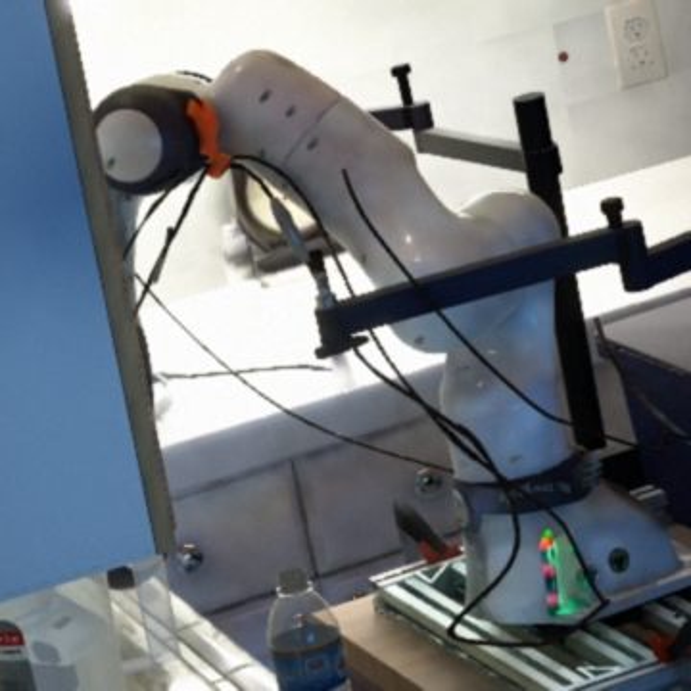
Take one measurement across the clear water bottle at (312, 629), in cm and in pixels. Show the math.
True size ≈ 6.2 cm
Edges: (267, 639), (337, 625)
Size in the image = √((337 - 267)² + (639 - 625)²) = 71 px
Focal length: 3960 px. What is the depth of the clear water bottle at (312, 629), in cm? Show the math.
Depth = focal length · true size / size in the image = 3960 · 6.2 / 71 = 345.8 cm
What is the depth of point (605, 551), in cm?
372.0
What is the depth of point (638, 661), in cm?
362.8
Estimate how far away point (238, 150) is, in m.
3.710
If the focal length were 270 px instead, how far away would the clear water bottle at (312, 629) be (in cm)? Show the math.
Depth = focal length · true size / size in the image = 270 · 6.2 / 71 = 23.6 cm
